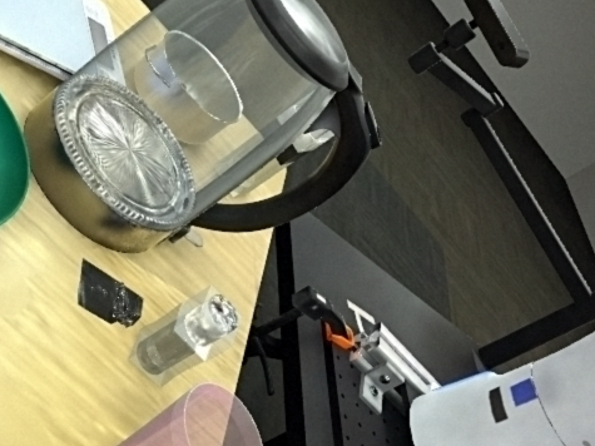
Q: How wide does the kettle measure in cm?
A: The kettle: about 25.4 cm.
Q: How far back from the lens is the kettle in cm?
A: It's 56.1 cm away.
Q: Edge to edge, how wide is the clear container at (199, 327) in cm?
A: The clear container at (199, 327): about 4.7 cm.
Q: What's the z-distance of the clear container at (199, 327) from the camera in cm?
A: About 56.5 cm.
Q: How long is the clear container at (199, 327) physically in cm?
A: 8.7 cm.
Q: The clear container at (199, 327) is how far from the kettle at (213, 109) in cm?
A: My estimate is 15.7 cm.
